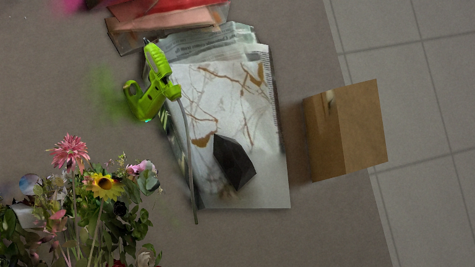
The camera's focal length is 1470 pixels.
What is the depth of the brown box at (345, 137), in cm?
353.1
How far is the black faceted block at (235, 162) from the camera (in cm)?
349.1
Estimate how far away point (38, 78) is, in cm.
310.4
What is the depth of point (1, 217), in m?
2.947
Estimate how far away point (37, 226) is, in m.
2.929
